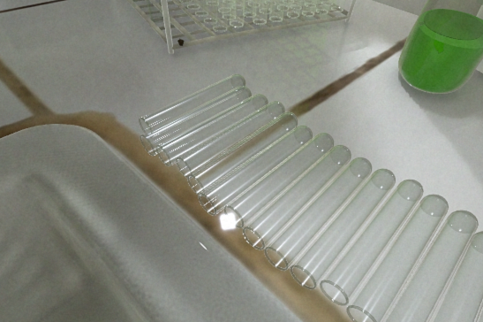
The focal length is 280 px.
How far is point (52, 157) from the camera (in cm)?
13.3
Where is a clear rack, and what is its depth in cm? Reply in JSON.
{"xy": [252, 3], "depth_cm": 23.2}
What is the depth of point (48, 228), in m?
0.13
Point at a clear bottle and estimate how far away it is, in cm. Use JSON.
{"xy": [449, 45], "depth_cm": 17.2}
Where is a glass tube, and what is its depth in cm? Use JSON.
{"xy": [324, 259], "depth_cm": 10.2}
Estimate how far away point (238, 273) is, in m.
0.10
